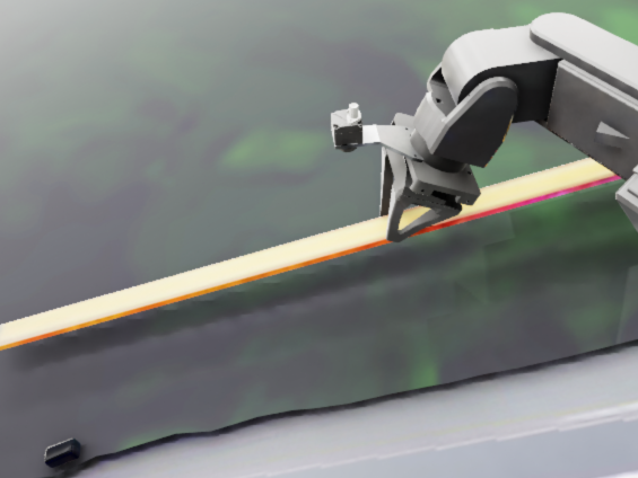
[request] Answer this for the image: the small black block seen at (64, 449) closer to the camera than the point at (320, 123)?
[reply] Yes.
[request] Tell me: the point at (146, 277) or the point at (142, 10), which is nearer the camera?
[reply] The point at (146, 277).
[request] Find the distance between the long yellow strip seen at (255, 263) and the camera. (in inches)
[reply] 27.1 inches.
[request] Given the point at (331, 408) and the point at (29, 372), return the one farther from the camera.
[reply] The point at (29, 372).
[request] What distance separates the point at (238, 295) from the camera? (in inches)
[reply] 28.4 inches.
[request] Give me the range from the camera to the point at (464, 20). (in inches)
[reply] 37.4 inches.
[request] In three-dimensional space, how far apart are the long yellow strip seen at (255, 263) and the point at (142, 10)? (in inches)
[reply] 31.6 inches.
